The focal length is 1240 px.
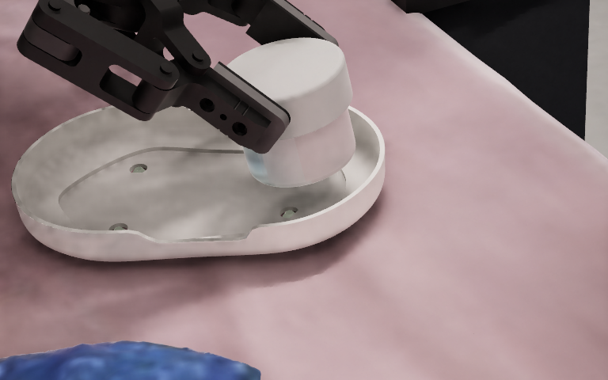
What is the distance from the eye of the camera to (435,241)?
1.702 feet

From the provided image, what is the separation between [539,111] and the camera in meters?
0.596

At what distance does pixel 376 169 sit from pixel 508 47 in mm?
257

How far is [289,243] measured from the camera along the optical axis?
0.507 metres

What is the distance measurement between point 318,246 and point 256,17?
0.345 ft

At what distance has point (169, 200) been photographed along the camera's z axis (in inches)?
21.99

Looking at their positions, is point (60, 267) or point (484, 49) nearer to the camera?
point (60, 267)

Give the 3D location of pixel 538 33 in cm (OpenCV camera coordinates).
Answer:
(14.4, -9.6, 75.6)

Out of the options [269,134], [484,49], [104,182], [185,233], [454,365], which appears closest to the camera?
[454,365]

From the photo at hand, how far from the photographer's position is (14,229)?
55.6cm

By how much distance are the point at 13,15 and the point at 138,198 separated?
0.762 ft

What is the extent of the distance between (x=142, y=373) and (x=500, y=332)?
13.5cm

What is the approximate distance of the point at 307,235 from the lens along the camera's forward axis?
50.7 centimetres

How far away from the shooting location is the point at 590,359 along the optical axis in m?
0.452

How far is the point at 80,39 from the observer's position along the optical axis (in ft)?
1.517

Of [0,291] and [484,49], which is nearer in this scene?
[0,291]

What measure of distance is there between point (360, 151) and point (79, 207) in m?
0.131

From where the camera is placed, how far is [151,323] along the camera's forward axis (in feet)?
1.617

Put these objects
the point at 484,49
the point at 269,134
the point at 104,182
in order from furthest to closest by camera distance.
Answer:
the point at 484,49
the point at 104,182
the point at 269,134

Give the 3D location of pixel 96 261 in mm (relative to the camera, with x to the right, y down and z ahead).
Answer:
(-89, 31, 530)

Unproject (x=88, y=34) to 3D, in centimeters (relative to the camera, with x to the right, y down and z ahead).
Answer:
(-8.1, -5.8, 46.2)

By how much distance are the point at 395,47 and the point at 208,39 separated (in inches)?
4.23

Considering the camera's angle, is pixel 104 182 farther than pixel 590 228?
Yes
